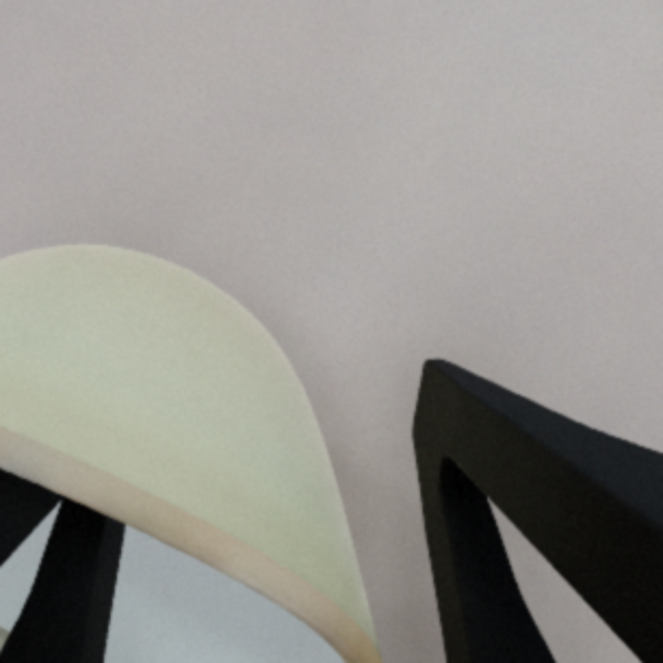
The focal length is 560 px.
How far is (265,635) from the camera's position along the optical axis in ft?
0.290

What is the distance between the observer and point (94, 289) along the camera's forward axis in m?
0.059

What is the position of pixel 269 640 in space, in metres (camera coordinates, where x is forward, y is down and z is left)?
(0.087, 0.054, 0.009)

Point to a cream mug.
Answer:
(76, 358)

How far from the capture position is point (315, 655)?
7.5cm

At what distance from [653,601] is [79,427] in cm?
4.1

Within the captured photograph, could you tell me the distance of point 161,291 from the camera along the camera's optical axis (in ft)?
0.218

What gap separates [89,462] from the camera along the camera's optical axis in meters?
0.035

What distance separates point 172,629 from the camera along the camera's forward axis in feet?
0.322

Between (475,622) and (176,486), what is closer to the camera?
(176,486)

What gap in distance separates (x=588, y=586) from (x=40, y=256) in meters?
0.072

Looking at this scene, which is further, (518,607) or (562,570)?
(518,607)

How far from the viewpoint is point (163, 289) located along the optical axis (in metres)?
0.068

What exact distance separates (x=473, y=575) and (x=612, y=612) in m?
0.032

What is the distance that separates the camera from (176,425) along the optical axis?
1.78 inches

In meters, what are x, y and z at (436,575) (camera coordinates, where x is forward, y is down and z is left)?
(0.071, 0.033, -0.015)

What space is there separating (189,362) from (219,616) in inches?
2.65
